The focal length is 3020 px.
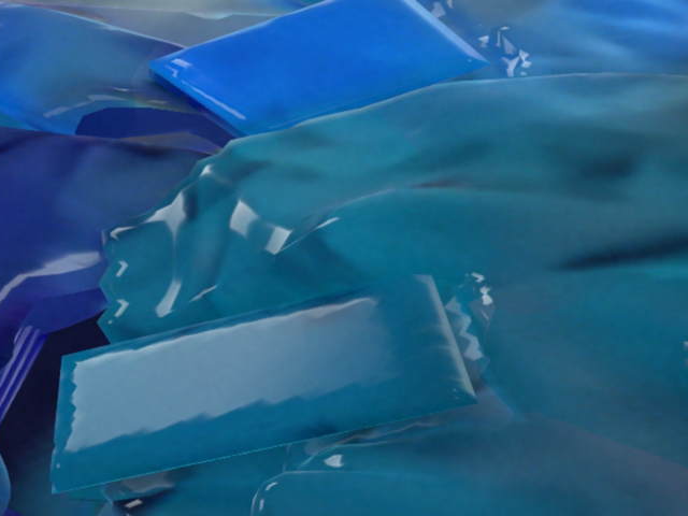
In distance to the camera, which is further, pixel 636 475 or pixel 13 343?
pixel 13 343

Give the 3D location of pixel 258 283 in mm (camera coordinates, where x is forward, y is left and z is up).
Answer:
(534, 15, -4)

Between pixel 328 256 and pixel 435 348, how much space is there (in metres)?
0.034

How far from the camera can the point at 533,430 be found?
49.8cm

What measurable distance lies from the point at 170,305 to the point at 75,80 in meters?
0.077

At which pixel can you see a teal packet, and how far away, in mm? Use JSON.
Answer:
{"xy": [108, 389], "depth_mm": 520}

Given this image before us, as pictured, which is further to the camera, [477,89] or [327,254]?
[477,89]

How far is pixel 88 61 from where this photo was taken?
608 millimetres

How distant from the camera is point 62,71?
0.603 m

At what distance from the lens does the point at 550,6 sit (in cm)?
62.1

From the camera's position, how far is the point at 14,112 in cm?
59.7

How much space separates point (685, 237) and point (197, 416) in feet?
0.327

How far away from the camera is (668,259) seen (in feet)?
1.773

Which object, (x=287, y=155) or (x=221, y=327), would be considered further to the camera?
(x=287, y=155)

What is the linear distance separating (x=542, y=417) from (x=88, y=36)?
0.519ft

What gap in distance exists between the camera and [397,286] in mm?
524

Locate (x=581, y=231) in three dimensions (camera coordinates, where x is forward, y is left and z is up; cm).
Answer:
(54.1, -4.2, 0.5)

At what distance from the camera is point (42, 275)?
549 mm
